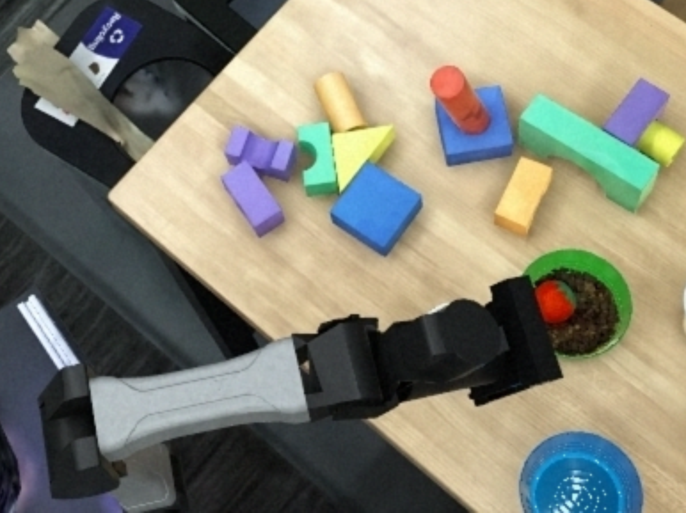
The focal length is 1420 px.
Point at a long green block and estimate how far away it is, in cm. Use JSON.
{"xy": [610, 165], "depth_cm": 153.4}
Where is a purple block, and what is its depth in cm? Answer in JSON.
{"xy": [637, 118], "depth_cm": 155.0}
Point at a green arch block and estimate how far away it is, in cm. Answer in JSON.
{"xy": [322, 142], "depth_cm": 164.7}
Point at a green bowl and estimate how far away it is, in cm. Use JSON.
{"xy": [583, 258], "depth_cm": 153.7}
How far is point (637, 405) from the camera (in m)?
1.500
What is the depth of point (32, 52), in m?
2.334
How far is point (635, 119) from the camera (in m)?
1.550
